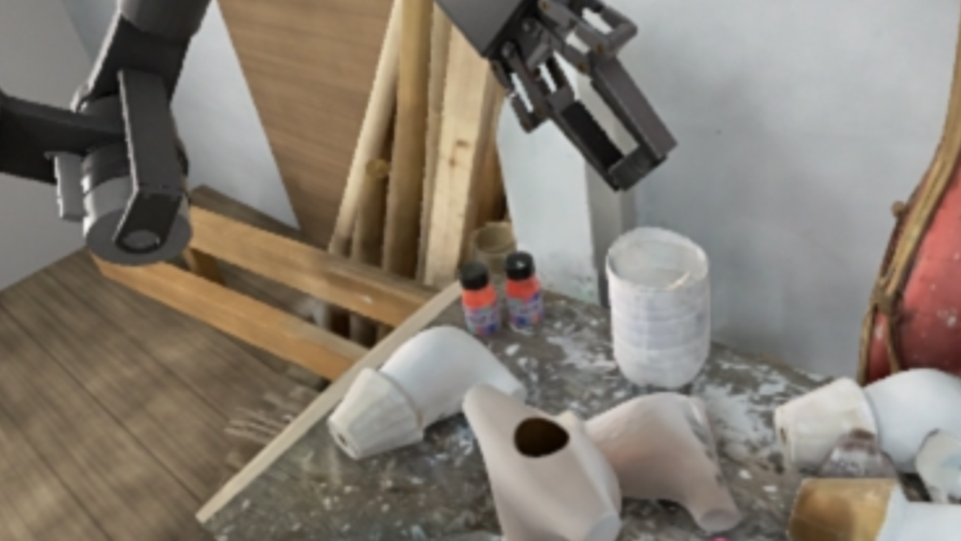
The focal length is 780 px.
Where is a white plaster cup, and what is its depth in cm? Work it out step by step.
Position in the image: (654, 320)
Edges: (658, 228), (658, 386)
Size in the image = 386 - 228 = 158 px
Real size: about 15.8 cm
Depth = focal length * real size / size in the image = 780 * 15.8 / 158 = 78.0 cm
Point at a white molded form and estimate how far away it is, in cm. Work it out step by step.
Position in the image: (526, 450)
Edges: (496, 511), (616, 478)
Size in the image = sqrt((616 - 496)^2 + (511 - 478)^2) = 124 px
Real size: about 8.7 cm
Depth = focal length * real size / size in the image = 780 * 8.7 / 124 = 54.7 cm
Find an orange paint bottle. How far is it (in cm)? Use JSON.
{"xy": [476, 317], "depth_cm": 89.7}
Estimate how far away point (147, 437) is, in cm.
153.7
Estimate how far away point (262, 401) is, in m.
1.57
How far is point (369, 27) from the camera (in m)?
1.38
